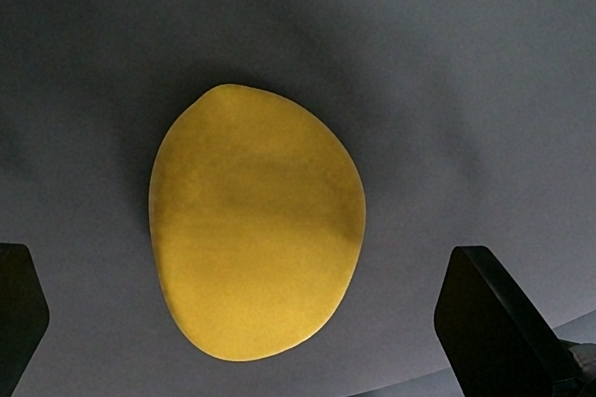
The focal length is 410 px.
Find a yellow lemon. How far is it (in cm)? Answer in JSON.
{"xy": [235, 166], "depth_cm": 7.3}
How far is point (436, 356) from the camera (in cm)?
21.5
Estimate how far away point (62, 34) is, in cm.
8.4
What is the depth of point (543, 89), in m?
0.09
